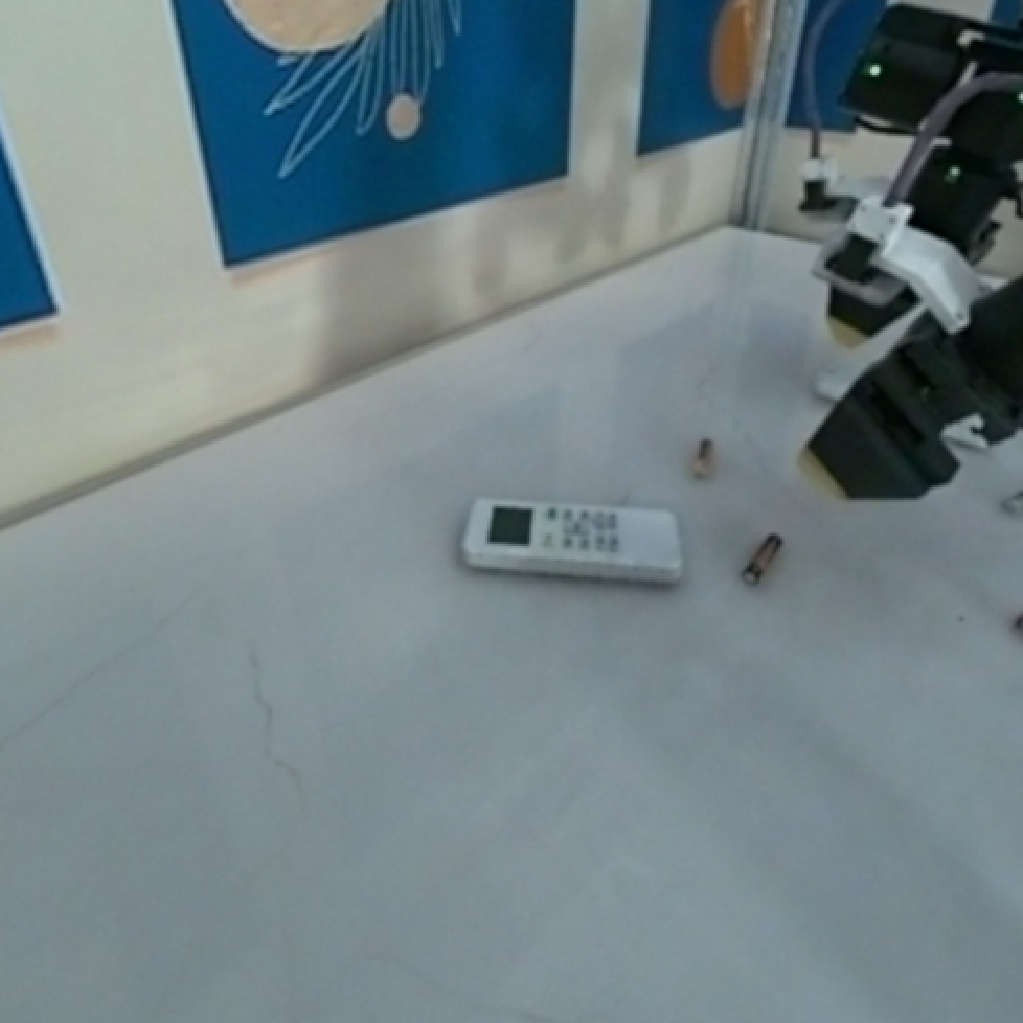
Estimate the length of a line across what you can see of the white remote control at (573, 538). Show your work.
Actual size ≈ 13.0 cm
Opposite edges: (464, 531), (679, 546)
Size in pixels = sqrt((679 - 464)^2 + (546 - 531)^2) = 216 px
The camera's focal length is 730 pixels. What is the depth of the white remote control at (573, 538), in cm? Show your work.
Distance = focal length * actual size / size in pixels = 730 * 13.0 / 216 = 43.9 cm
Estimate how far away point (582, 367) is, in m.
0.688
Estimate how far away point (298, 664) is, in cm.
39.4
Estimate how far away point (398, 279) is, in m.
0.697
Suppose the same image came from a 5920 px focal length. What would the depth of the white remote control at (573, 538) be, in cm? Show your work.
Distance = focal length * actual size / size in pixels = 5920 * 13.0 / 216 = 356.3 cm
